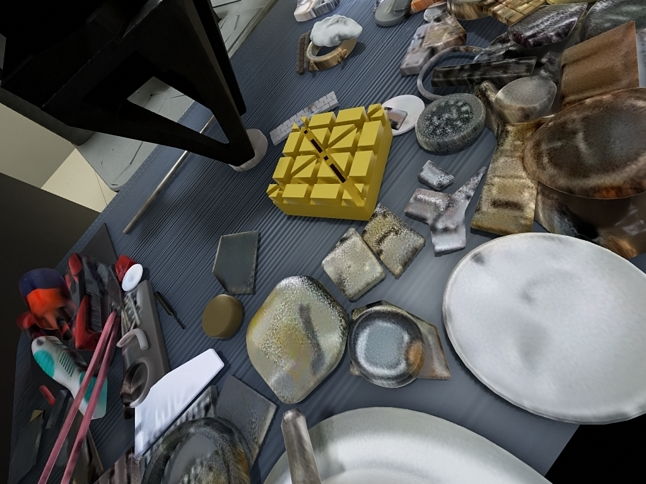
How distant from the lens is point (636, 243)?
0.068 metres

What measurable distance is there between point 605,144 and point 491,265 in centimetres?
4.2

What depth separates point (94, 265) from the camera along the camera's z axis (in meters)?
0.199

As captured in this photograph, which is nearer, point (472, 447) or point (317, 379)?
point (472, 447)

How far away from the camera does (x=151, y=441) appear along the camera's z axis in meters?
0.110

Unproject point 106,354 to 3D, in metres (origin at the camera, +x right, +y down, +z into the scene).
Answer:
(-0.121, 0.063, 0.135)

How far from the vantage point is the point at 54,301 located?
0.171 metres

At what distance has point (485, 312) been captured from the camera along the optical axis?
2.72 inches

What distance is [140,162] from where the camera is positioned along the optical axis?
0.297m

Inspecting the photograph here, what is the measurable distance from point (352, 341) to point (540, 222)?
0.076m

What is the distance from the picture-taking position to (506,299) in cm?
6.8

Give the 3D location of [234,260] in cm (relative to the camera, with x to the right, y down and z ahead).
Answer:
(-5.0, 1.1, 13.7)

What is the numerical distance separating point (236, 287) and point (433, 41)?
0.171m

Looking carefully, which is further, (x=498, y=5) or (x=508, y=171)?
(x=498, y=5)

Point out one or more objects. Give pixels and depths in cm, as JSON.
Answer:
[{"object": "small mottled block", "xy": [382, 236], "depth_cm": 10.2}, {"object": "small square block", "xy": [342, 262], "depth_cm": 10.3}, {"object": "small watch", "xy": [402, 358], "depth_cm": 7.6}, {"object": "brown oval watch case", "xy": [577, 164], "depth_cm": 6.9}, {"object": "yellow holder block", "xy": [351, 149], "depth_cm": 10.9}]

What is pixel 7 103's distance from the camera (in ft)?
1.216

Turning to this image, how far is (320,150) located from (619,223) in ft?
0.363

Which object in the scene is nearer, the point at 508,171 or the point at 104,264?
the point at 508,171
